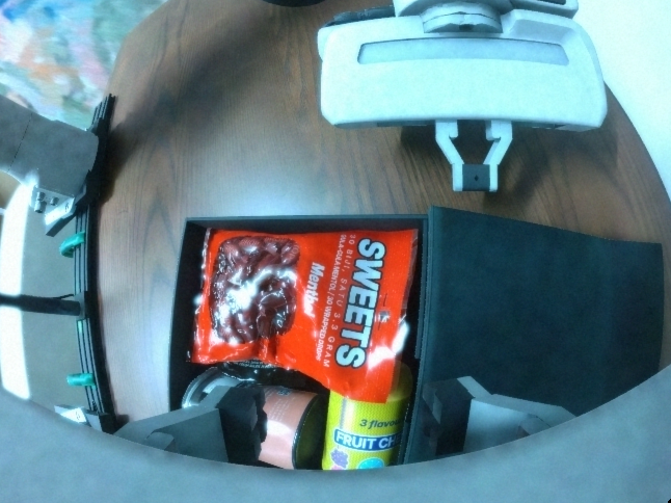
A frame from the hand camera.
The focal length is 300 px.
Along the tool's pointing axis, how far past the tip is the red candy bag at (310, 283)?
0.091 meters.

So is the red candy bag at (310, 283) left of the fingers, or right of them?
Left.

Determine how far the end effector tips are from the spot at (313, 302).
0.092 meters.

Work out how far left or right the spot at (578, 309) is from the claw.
Right: 0.171 meters.

